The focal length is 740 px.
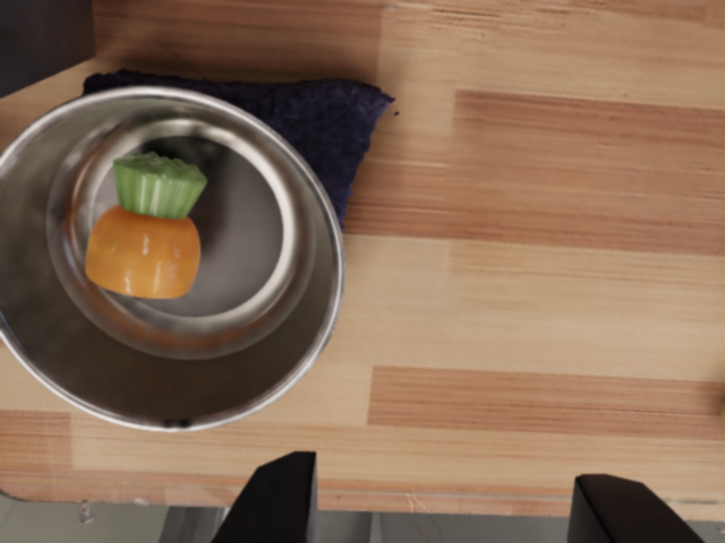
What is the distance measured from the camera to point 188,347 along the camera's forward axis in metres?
0.287

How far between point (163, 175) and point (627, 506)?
0.556ft

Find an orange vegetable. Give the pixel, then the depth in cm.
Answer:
(153, 214), 24.4 cm

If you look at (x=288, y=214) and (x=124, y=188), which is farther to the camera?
(x=288, y=214)

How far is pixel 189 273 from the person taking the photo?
254 mm

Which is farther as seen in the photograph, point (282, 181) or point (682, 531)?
point (282, 181)

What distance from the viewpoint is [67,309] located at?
0.268 meters

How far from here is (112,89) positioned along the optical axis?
213 millimetres

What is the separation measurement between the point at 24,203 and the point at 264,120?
3.31 inches

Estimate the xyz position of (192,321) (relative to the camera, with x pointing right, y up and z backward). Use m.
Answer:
(-0.067, -0.020, -0.290)

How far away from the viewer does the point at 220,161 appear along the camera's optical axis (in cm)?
26.9

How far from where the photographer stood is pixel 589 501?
0.138m

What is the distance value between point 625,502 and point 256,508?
6.8cm

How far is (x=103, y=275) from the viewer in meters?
0.242

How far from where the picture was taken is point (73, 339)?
0.263 m

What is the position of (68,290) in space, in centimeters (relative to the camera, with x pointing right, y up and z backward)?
(-10.8, -0.7, -27.2)

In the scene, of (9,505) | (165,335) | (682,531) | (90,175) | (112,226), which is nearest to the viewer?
(682,531)

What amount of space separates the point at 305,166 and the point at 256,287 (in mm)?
77
